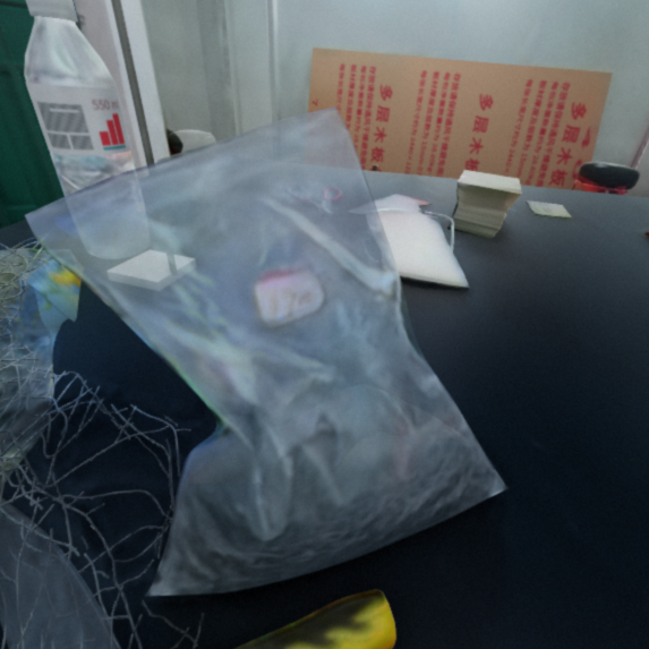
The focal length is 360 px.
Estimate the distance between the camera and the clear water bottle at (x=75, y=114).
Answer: Approx. 313mm.
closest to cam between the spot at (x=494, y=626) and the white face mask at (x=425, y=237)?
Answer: The spot at (x=494, y=626).
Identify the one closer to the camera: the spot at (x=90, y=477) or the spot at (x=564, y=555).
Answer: The spot at (x=564, y=555).
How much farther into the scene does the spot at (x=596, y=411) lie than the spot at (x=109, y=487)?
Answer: Approx. 38mm.
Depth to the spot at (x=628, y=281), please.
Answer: Approx. 395mm.
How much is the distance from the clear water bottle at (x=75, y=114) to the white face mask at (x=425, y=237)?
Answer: Approx. 362mm.
